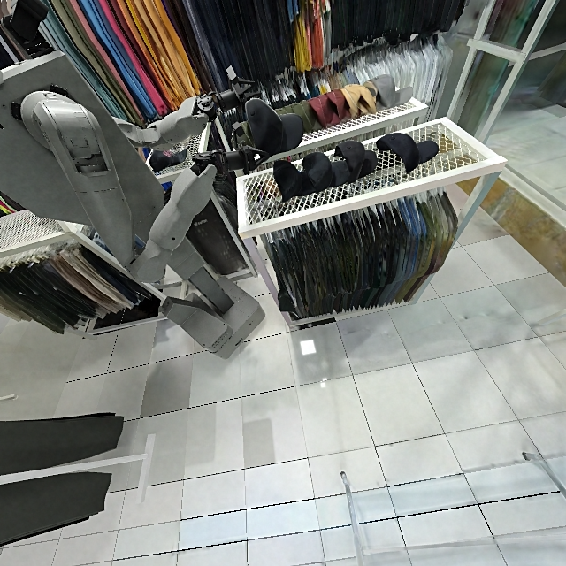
Say the depth of the black cap at (263, 120). In centimetres, please. Leave out the unit.
Answer: 73.2
Is point (302, 187) farther from the camera than the maroon cap at (318, 119), or is it the other way around?
Answer: maroon cap at (318, 119)
I want to know how far the tan cap at (349, 107) is from the camera. In centimetres, please. Leave out the unit.
Answer: 110.4
So which is further, the white rack at (67, 226) or point (145, 92)?
Answer: point (145, 92)
What depth would a depth sensor at the camera report for point (100, 255)? In centimetres, please. Leave out the unit.
Answer: 126.3
Tell me the distance between the camera and the dark clothes at (60, 506). In centimetres, please. Leave out the unit.
Answer: 100.8
So how far away from us is point (64, 241) in this picture? In centimetres, please. Leave out the unit.
Answer: 130.6
